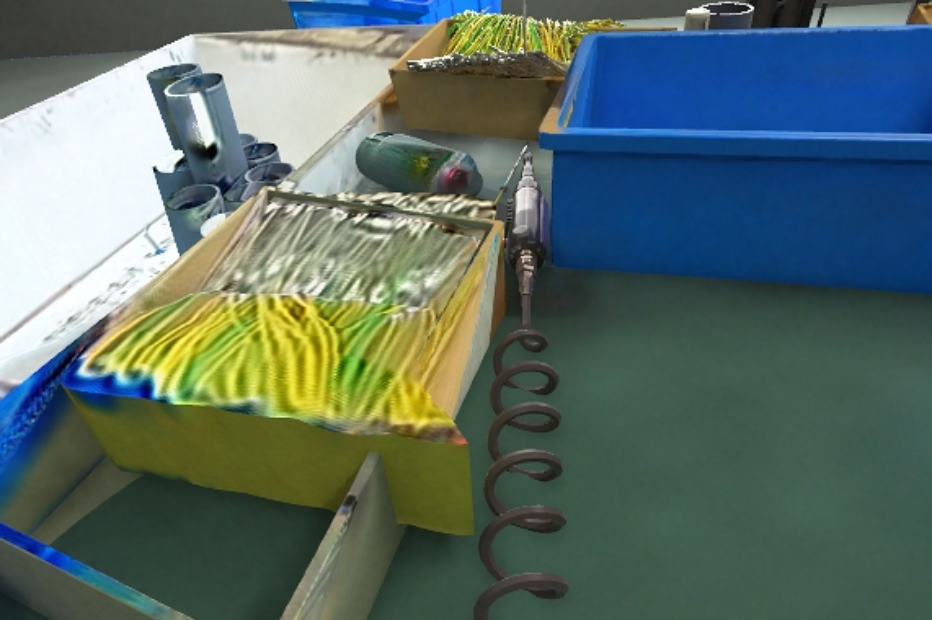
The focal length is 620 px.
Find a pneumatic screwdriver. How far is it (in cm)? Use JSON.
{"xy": [526, 260], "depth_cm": 59.6}
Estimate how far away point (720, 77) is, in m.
0.72
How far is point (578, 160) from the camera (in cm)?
55.1
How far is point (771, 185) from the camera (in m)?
0.52
